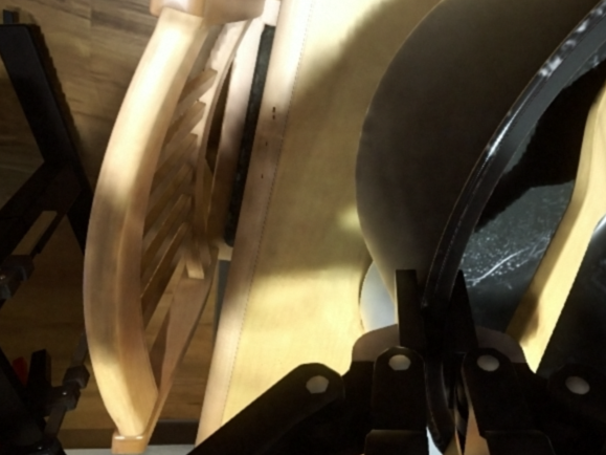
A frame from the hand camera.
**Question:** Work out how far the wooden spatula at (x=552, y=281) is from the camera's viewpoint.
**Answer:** 17.1 centimeters

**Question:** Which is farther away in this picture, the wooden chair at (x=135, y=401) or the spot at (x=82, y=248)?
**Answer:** the spot at (x=82, y=248)

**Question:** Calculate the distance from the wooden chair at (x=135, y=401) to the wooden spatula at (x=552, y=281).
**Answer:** 44.7 centimeters

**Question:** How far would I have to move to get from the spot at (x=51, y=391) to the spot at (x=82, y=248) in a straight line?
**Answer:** 62.2 centimeters

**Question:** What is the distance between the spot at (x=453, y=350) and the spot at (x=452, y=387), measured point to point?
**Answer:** 1.2 centimeters

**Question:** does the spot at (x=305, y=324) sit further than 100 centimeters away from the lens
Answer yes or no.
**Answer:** no

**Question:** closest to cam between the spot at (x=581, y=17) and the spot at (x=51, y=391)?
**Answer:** the spot at (x=581, y=17)

